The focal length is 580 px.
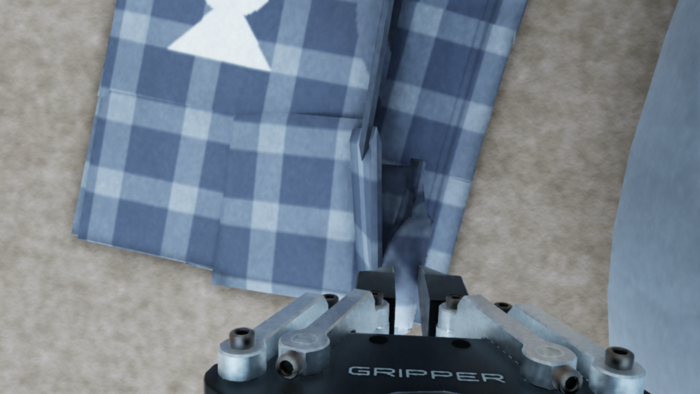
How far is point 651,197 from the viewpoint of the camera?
0.20m

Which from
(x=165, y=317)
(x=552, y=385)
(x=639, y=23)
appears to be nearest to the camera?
(x=552, y=385)

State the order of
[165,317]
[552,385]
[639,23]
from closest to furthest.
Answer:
[552,385] → [639,23] → [165,317]

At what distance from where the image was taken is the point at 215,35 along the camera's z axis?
292 mm

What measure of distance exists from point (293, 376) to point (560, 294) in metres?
0.22

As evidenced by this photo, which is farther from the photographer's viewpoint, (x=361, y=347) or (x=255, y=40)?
(x=255, y=40)

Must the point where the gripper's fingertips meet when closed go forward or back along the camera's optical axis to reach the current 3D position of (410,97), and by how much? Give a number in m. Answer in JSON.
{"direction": "forward", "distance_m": 0.058}

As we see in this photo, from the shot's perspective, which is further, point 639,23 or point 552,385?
point 639,23

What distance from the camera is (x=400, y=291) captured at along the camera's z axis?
222 millimetres

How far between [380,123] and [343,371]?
0.19m

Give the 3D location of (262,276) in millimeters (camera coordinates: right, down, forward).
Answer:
(-45, 40, 294)

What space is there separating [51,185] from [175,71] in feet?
0.31

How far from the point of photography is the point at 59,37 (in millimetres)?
307

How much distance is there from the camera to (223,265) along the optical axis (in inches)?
11.76

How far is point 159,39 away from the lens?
294 millimetres

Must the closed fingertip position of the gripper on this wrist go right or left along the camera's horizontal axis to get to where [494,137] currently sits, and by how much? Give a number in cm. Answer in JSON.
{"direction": "right", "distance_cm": 5.2}

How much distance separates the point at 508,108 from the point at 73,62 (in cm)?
23.0

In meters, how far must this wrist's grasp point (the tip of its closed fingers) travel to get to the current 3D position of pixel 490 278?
0.09

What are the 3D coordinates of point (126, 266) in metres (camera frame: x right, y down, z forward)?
(-0.122, 0.038, 0.314)

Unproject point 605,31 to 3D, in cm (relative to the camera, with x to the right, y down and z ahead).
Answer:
(12.8, -8.3, 29.0)

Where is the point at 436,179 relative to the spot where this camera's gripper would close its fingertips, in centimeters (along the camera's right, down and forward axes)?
(2.2, -3.9, 6.0)

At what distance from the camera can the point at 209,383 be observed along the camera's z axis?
117mm

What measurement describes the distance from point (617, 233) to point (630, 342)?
0.04 metres

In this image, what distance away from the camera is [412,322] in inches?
9.34

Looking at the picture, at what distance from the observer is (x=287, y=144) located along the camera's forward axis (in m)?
0.29

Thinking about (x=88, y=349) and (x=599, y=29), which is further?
(x=88, y=349)

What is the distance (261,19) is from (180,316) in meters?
0.16
